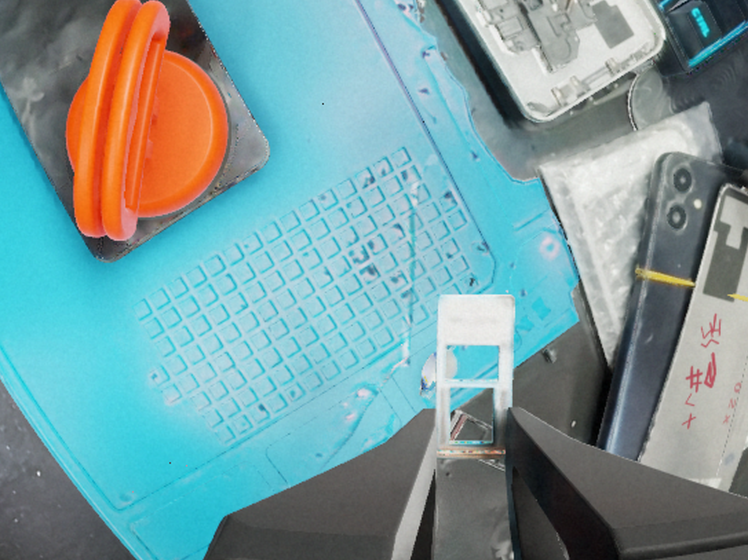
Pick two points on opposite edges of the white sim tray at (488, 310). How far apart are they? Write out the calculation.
Actual size ≈ 1.6 cm
Opposite edges: (435, 376), (512, 377)
Size in pixels = √((512 − 435)² + (377 − 376)²) = 77 px
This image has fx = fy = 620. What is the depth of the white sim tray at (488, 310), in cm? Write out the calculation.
Depth = focal length × actual size ÷ size in pixels = 620 × 1.6 ÷ 77 = 12.9 cm
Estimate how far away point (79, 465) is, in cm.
19.6
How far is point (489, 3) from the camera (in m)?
0.235
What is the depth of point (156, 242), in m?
0.208
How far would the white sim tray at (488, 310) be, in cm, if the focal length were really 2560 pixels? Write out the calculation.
Depth = focal length × actual size ÷ size in pixels = 2560 × 1.6 ÷ 77 = 53.2 cm
